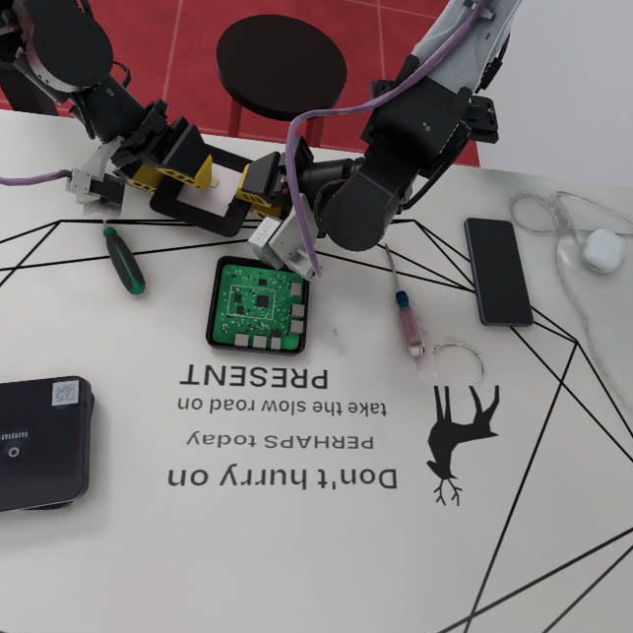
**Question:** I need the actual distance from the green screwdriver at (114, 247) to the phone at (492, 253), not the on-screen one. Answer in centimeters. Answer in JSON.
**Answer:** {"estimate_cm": 48.1}

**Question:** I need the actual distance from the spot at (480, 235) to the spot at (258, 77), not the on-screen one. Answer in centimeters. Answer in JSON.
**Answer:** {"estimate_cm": 71.9}

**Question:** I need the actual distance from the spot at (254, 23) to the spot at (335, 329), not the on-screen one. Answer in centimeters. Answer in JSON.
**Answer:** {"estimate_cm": 95.1}

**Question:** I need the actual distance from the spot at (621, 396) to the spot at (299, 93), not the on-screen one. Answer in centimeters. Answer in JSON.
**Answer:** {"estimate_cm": 90.2}

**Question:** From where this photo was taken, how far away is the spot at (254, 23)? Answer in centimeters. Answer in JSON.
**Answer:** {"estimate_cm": 109.4}

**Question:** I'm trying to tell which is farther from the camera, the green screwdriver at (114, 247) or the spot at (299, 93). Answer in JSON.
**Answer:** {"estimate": "spot at (299, 93)"}

